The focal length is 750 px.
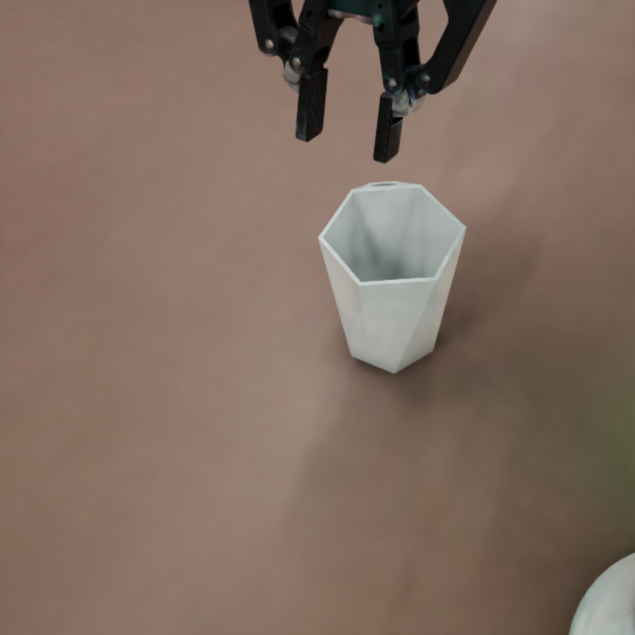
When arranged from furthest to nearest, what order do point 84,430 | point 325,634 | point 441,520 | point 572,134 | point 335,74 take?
point 335,74
point 572,134
point 84,430
point 441,520
point 325,634

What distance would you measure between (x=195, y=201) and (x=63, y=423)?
215mm

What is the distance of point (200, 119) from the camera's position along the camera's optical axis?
68.3 centimetres

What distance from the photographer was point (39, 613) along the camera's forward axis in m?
0.430

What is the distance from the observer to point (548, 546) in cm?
43.3

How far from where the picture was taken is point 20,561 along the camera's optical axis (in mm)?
449

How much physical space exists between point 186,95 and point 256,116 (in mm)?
77

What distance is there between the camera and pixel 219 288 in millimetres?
564

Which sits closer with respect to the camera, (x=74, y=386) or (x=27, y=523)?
(x=27, y=523)

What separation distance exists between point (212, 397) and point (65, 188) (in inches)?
10.08

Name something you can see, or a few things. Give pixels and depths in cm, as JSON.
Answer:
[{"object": "white cup", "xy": [376, 242], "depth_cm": 50.0}]

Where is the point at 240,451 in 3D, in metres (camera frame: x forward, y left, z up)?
(0.482, 0.049, -0.086)

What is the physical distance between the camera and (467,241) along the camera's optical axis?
57.5cm

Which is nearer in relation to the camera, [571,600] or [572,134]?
[571,600]

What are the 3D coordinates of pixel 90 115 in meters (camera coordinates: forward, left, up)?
(0.698, 0.210, 0.187)

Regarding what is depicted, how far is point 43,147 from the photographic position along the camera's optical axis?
26.59 inches

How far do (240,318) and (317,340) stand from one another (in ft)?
0.196

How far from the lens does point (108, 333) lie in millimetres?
546
